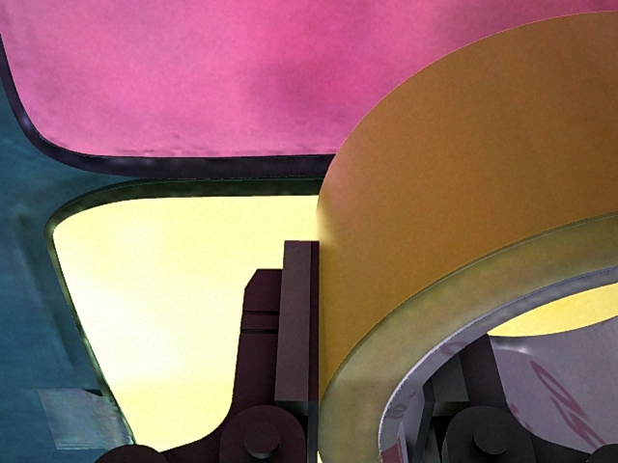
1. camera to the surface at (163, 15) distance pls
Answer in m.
0.187 m
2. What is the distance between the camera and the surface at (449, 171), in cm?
9.5 cm
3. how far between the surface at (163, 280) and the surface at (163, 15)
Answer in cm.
10.8 cm
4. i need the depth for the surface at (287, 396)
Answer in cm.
10.0 cm
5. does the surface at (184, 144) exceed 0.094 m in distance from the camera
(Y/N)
Y
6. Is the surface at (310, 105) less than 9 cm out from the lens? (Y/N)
N
